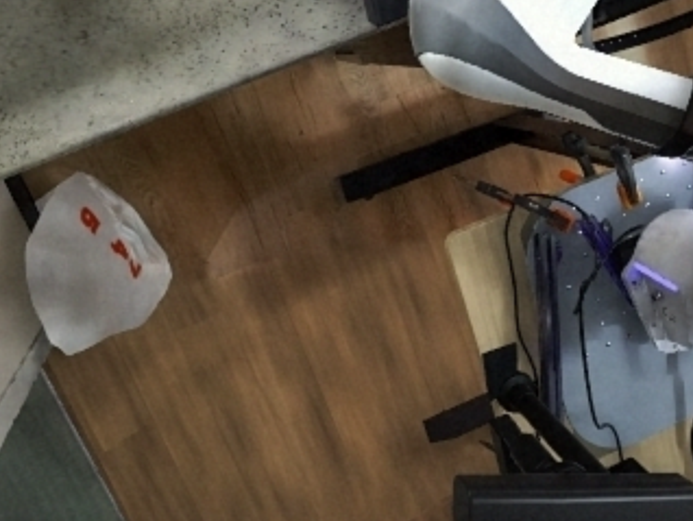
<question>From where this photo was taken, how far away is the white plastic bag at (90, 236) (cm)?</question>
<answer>133</answer>
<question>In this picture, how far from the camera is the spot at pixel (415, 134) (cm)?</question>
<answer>170</answer>
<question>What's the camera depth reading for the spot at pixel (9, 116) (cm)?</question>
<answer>68</answer>
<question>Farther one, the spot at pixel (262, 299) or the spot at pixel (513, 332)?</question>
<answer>spot at pixel (262, 299)</answer>
